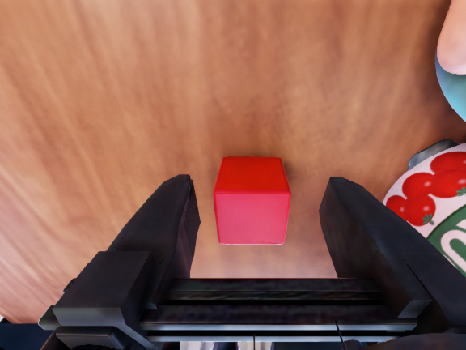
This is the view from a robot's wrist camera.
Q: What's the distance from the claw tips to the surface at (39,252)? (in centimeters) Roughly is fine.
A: Around 16 cm, I'd say.
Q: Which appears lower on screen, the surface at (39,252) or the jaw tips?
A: The surface at (39,252) is lower in the photo.
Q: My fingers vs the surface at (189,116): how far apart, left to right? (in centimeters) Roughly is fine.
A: Roughly 3 cm left.
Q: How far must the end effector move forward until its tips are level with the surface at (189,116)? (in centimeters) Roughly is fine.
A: Something like 2 cm.
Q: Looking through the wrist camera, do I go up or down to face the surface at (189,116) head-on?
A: Up, in the image.
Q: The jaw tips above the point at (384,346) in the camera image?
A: Yes.
